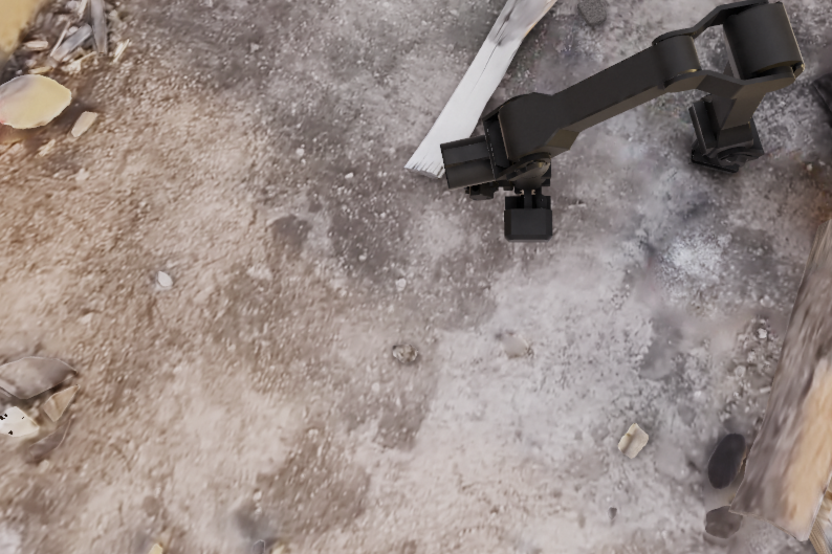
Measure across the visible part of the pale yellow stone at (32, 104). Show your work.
True size ≈ 8.3 cm
Endpoints: (32, 74), (32, 127)
Size in pixels = 127 − 74 = 53 px
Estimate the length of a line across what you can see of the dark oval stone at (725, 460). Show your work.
True size ≈ 7.5 cm
Endpoints: (713, 486), (740, 433)
Size in pixels = √((740 − 713)² + (486 − 433)²) = 59 px
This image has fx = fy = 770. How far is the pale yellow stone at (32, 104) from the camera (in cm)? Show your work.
Distance from the camera = focal length × true size / size in pixels = 770 × 8.3 / 53 = 120.6 cm
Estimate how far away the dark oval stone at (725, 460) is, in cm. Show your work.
Distance from the camera = focal length × true size / size in pixels = 770 × 7.5 / 59 = 97.9 cm
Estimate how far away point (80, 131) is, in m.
1.209
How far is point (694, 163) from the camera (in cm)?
109.6
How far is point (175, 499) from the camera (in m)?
1.065
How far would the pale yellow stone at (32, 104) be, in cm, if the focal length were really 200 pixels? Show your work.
Distance from the camera = focal length × true size / size in pixels = 200 × 8.3 / 53 = 31.3 cm
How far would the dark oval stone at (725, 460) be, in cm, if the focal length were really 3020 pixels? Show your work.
Distance from the camera = focal length × true size / size in pixels = 3020 × 7.5 / 59 = 383.9 cm
